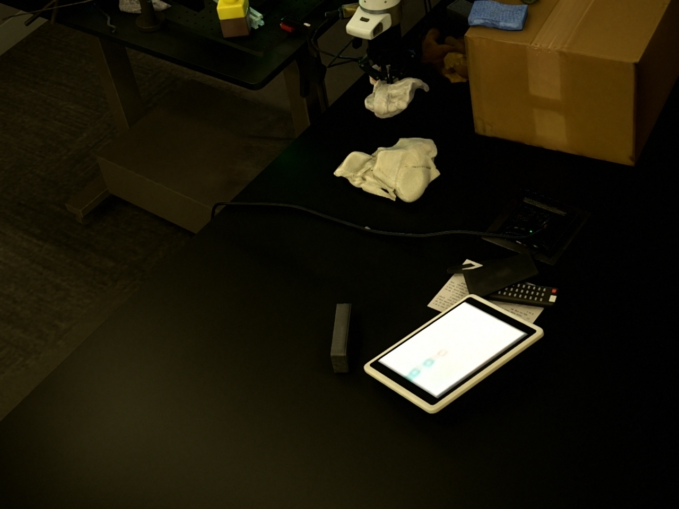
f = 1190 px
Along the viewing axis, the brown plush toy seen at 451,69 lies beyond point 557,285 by 1.5 ft.
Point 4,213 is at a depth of 12.4 ft.
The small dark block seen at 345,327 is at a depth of 7.1 ft.
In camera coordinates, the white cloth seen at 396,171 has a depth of 8.1 ft.
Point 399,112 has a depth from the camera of 8.6 ft.
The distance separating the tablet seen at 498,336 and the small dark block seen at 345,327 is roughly 0.9 ft.
